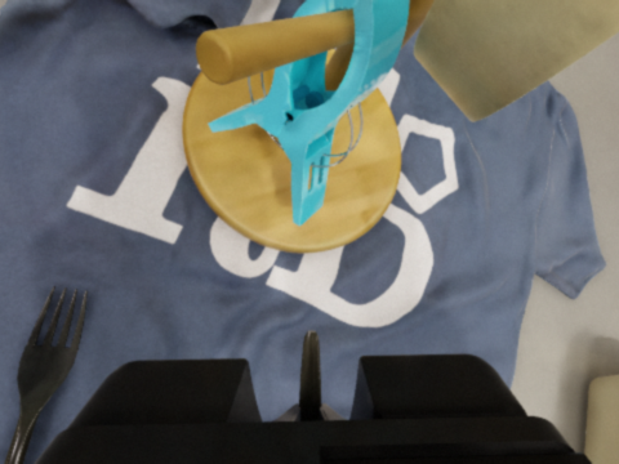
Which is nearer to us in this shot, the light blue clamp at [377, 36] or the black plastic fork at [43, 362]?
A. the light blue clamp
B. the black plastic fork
A
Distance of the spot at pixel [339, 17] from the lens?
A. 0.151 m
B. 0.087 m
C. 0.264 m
B
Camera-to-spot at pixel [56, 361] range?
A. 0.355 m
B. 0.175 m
B
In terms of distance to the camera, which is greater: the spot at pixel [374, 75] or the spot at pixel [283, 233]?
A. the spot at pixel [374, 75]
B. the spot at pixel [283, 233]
B
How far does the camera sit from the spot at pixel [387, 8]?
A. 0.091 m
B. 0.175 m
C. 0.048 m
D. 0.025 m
A
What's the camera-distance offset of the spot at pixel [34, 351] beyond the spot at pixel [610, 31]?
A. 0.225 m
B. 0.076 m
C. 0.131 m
C
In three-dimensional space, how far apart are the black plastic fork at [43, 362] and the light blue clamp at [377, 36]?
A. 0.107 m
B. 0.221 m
B
